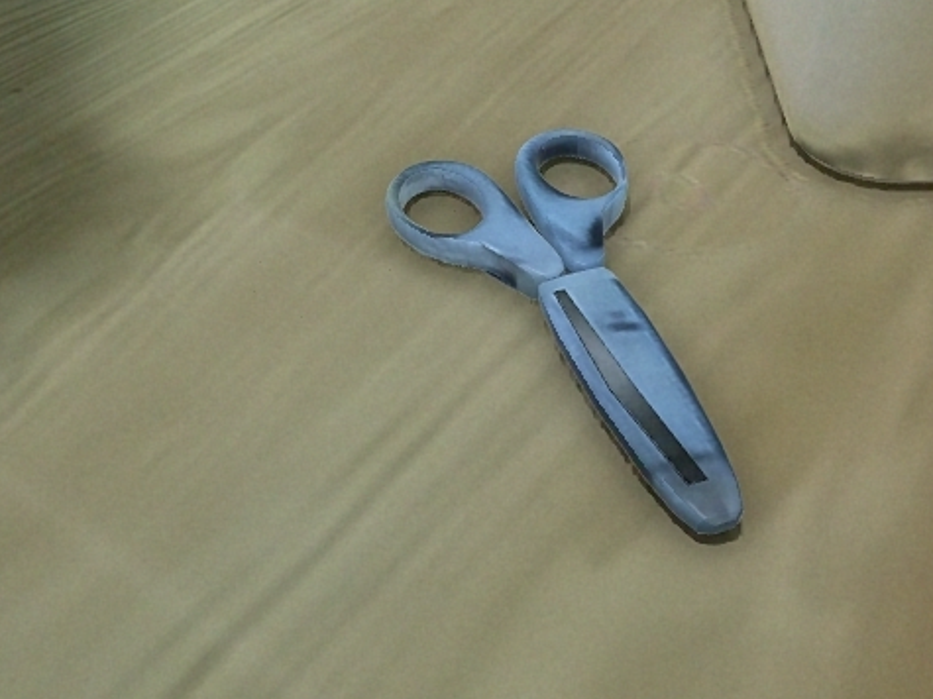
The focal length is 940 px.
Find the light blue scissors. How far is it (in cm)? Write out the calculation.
Position in the image: (507, 226)
Endpoints: (414, 247), (626, 194)
Size in pixels = √((626 - 414)² + (247 - 194)²) = 219 px
Real size ≈ 5.5 cm
Depth = focal length · real size / size in pixels = 940 · 5.5 / 219 = 23.6 cm
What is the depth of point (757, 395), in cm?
20.1
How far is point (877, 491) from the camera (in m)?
0.183
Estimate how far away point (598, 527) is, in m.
0.181
